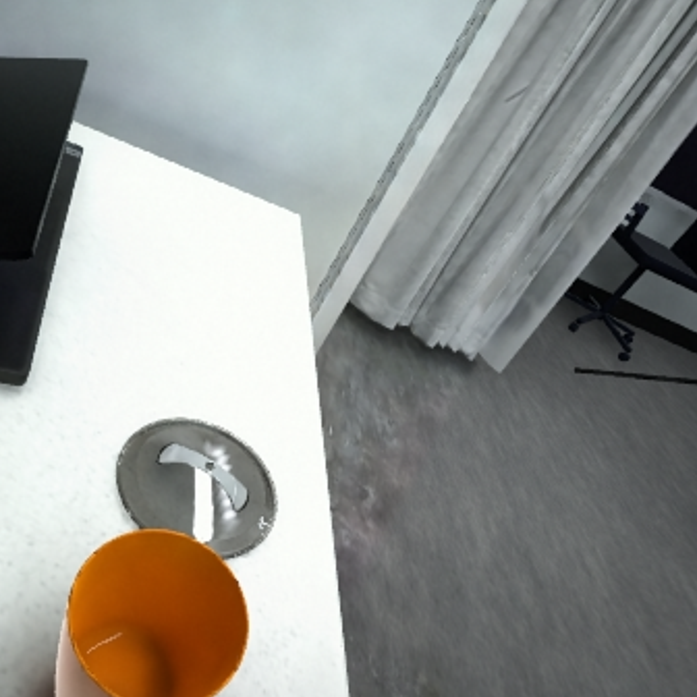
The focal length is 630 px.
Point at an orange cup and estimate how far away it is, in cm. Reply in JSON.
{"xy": [191, 617], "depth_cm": 30.9}
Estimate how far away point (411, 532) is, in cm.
178.1
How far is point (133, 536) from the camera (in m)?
0.288
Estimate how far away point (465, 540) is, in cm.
185.8
